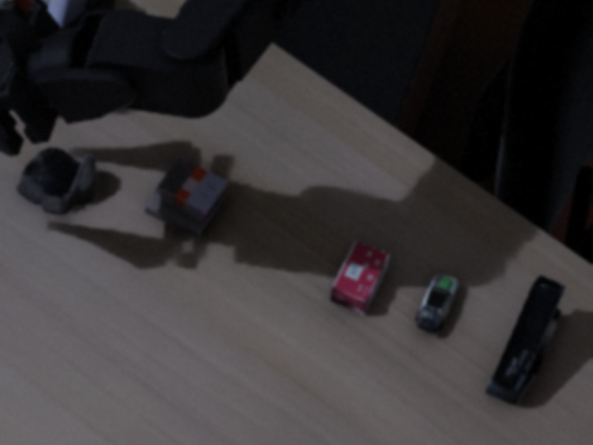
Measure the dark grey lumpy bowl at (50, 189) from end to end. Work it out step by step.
True span ≈ 6.8 cm
Opposite edges: (20, 180), (97, 180)
Apparent span = 97 - 20 = 77 px
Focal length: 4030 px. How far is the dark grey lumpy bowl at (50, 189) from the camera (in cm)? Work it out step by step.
Distance from the camera = focal length * true span / apparent span = 4030 * 6.8 / 77 = 355.9 cm
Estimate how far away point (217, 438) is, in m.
3.37
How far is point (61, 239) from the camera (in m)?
3.50
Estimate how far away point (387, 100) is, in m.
4.21
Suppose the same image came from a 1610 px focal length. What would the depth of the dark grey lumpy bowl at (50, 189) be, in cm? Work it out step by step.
Distance from the camera = focal length * true span / apparent span = 1610 * 6.8 / 77 = 142.2 cm
